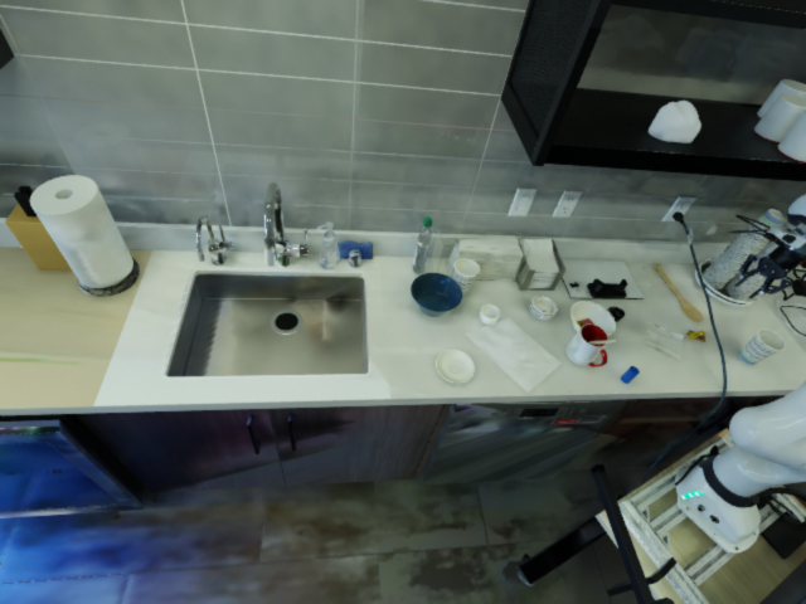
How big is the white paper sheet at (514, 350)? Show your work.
Real size ≈ 24.6 cm
Edges: (488, 326), (545, 378)
Size in pixels = √((545 − 488)² + (378 − 326)²) = 77 px
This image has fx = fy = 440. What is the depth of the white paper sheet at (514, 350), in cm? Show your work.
Depth = focal length × real size ÷ size in pixels = 440 × 24.6 ÷ 77 = 140.6 cm
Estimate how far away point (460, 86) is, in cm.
121.3
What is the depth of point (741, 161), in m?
1.09
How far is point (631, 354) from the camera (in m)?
1.50
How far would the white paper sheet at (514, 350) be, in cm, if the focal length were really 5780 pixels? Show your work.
Depth = focal length × real size ÷ size in pixels = 5780 × 24.6 ÷ 77 = 1846.6 cm
